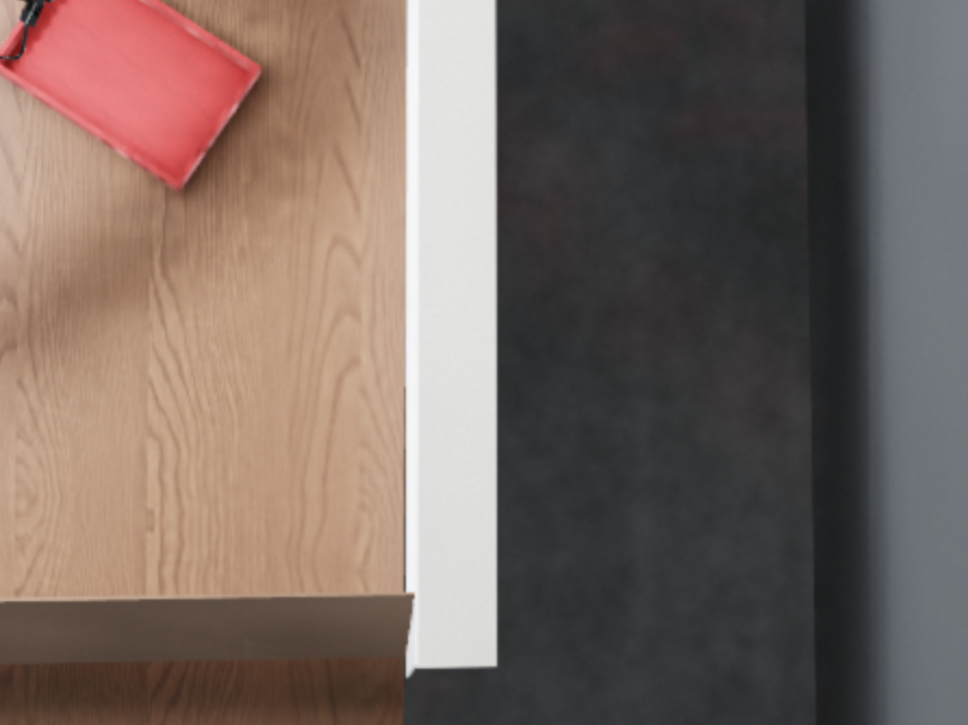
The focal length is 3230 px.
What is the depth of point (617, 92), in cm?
523.8
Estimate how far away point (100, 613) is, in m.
4.075
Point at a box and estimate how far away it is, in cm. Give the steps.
Location: (150, 98)
Endpoints: (84, 129), (166, 4)
Size in the image = sqrt((166 - 84)**2 + (129 - 4)**2) = 149 px
Real size ~ 20.9 cm
Depth = focal length * real size / size in the image = 3230 * 20.9 / 149 = 453.1 cm
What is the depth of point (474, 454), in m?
4.017
